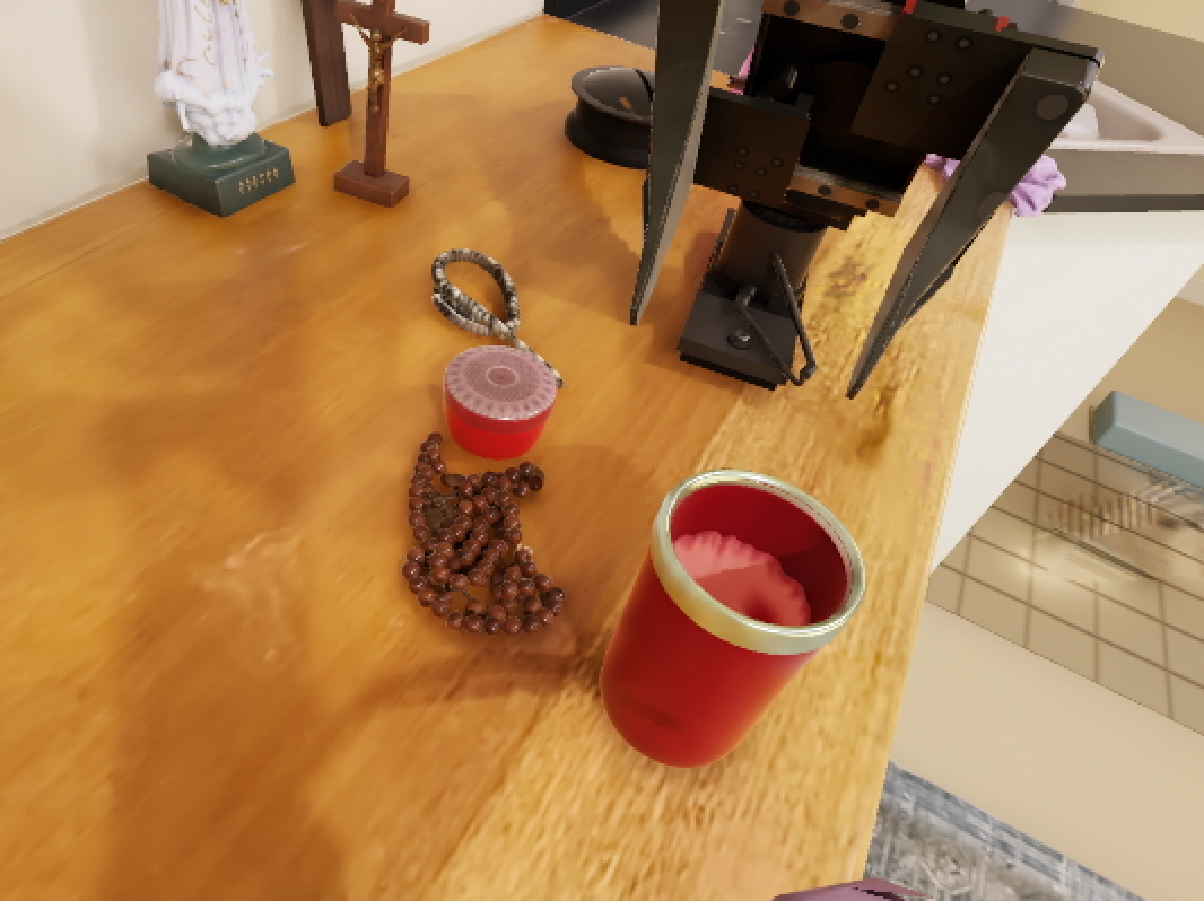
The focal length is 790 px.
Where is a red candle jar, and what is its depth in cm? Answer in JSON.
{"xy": [782, 570], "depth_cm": 31.5}
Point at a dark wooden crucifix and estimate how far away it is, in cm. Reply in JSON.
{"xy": [321, 46], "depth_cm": 67.5}
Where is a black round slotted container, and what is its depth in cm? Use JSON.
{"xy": [624, 150], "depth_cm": 73.7}
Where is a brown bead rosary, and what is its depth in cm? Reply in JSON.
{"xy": [437, 540], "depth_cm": 39.0}
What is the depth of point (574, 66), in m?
0.92
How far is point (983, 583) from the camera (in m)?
1.66
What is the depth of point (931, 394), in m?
0.55
